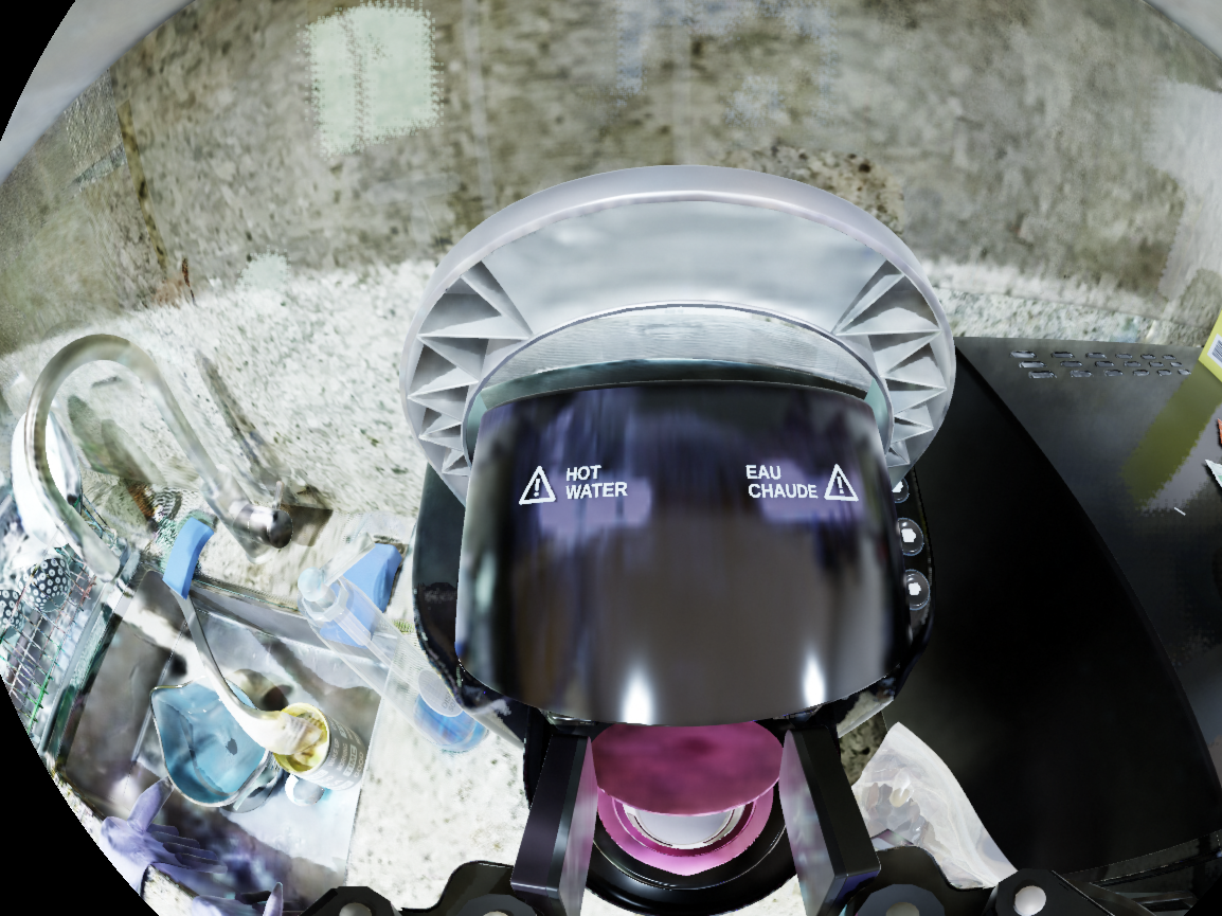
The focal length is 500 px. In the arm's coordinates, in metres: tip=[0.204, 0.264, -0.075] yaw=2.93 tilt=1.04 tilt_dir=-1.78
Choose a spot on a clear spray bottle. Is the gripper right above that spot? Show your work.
Clear spray bottle: pixel (392, 668)
Going straight down, the gripper lands at: (687, 773)
Offset right in the picture ≈ -0.171 m
Offset up in the picture ≈ 0.067 m
Picture right, in the arm's axes = (cos(yaw), sin(yaw)) = (cos(2.93), sin(2.93)) = (-0.978, 0.210)
Picture up, in the arm's axes = (-sin(yaw), cos(yaw)) = (-0.210, -0.978)
Move = offset right * picture right + offset up * picture up = -0.171 * (-0.978, 0.210) + 0.067 * (-0.210, -0.978) = (0.153, -0.101) m
Goal = tip + move = (0.204, 0.264) + (0.153, -0.101) = (0.357, 0.163) m
Length of the move = sqrt(0.153^2 + (-0.101)^2) = 0.183 m
Lined up (within 0.02 m)? 0.183 >= 0.02, so no
